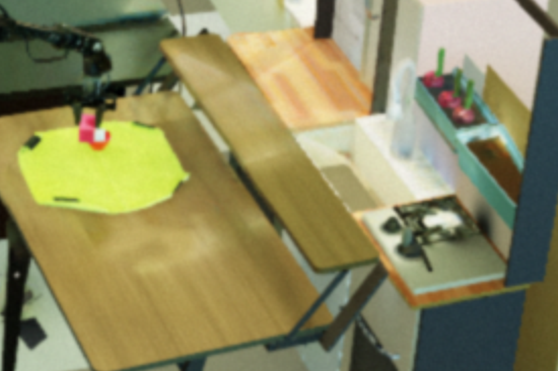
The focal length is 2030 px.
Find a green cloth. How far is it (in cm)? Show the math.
Pixel: (141, 171)
Edge pixels: (20, 167), (180, 167)
Size in pixels = 180 - 20 = 160 px
Physical size ≈ 29.8 cm
Distance = focal length · physical size / size in pixels = 2030 · 29.8 / 160 = 378.1 cm
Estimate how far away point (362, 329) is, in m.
4.000
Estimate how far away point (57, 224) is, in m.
3.642
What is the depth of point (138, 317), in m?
3.436
